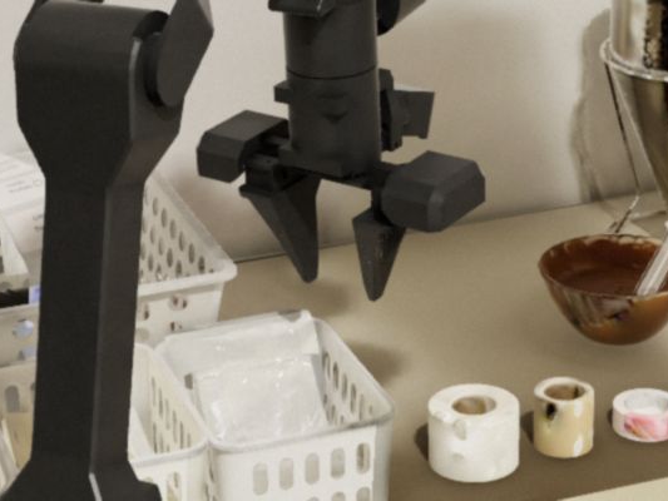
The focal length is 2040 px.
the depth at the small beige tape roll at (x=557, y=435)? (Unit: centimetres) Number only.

136

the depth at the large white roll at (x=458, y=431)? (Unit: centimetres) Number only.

132

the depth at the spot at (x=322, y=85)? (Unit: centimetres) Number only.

123

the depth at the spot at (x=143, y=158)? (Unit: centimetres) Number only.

101

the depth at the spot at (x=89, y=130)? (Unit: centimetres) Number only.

99

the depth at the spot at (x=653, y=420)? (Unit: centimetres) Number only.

137

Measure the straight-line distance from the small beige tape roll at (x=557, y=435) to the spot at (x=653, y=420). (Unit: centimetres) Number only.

7

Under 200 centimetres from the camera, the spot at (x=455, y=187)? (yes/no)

Yes.

